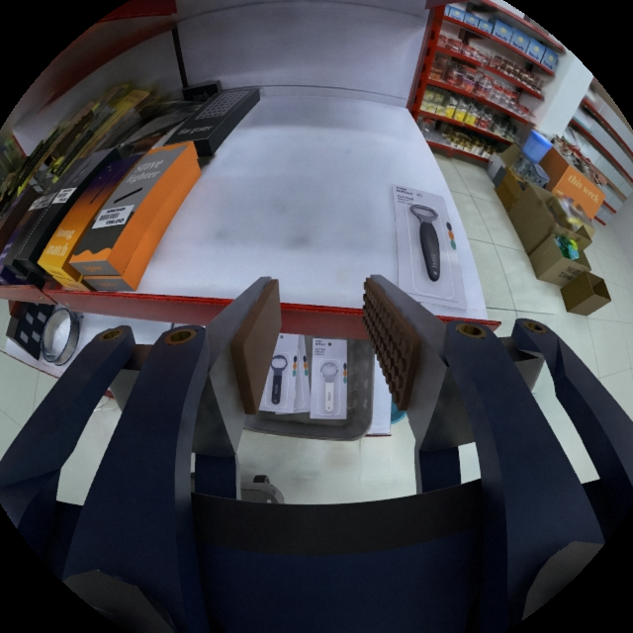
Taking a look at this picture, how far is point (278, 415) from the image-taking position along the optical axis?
0.454m

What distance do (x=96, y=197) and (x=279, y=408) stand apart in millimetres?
446

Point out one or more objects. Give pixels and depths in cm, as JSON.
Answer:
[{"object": "black opener card", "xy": [427, 283], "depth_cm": 21.5}, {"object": "long match box", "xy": [60, 241], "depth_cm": 16.2}, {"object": "grey basket", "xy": [361, 388], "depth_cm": 45.5}, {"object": "black grater box", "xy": [209, 116], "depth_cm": 30.0}, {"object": "stove lighter box", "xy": [118, 222], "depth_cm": 17.0}]

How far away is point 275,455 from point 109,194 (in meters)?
1.067

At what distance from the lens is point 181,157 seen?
218 millimetres

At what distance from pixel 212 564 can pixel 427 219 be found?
294 mm

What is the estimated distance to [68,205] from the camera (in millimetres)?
181

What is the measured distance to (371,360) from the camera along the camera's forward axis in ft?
1.455

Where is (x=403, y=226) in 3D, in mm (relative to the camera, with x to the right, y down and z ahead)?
(90, -94, 242)

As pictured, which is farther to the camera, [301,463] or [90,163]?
[301,463]

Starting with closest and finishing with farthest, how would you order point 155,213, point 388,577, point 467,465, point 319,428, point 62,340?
point 388,577 → point 155,213 → point 319,428 → point 62,340 → point 467,465

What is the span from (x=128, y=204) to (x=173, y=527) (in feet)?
0.890

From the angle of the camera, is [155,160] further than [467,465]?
No

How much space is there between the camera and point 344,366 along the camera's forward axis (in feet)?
1.627

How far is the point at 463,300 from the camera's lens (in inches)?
8.26

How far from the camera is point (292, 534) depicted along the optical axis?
16 mm

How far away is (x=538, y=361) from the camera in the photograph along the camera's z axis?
0.122 ft

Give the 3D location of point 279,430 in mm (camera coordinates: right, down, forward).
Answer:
(-63, 193, 395)
